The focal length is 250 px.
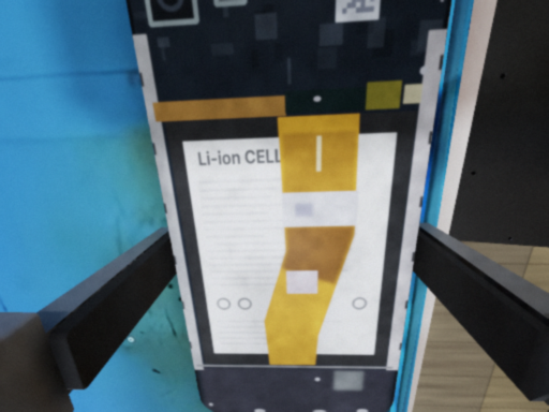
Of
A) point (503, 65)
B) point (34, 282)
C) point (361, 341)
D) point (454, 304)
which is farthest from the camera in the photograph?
point (503, 65)

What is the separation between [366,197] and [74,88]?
10.0 cm

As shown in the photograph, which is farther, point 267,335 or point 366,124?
point 267,335

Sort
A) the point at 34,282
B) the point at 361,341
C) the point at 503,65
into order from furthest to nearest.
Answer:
the point at 503,65
the point at 34,282
the point at 361,341

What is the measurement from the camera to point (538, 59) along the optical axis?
1.509 ft

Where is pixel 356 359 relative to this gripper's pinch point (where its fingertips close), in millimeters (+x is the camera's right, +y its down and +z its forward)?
(23, 41, 4)

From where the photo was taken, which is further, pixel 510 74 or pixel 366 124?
pixel 510 74

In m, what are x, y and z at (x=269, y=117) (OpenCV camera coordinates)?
(-0.001, -0.023, 0.063)

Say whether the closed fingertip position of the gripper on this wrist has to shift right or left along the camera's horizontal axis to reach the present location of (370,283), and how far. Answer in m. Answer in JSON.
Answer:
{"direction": "right", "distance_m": 0.024}

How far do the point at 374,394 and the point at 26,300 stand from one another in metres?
0.15

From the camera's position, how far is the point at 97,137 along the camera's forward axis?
86 mm

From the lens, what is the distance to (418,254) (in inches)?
2.81

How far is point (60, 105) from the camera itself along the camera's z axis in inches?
3.30

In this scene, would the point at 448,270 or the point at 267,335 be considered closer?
the point at 448,270

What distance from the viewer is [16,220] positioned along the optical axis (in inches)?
3.83

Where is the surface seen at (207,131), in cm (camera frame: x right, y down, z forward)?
(-1.8, -2.0, 6.5)

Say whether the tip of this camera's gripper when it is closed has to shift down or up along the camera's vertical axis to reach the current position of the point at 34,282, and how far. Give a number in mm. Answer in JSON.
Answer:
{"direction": "down", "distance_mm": 20}

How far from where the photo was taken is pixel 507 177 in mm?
525

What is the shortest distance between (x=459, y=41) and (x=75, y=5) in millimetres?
114

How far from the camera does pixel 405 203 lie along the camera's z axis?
68 millimetres

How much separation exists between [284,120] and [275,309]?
5.9 centimetres

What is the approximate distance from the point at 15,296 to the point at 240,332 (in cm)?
10.5

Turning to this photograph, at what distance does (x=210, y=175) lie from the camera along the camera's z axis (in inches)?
2.69

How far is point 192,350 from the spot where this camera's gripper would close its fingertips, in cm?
5.2

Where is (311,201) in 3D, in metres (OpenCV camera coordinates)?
(0.010, -0.001, 0.069)

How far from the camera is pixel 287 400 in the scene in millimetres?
93
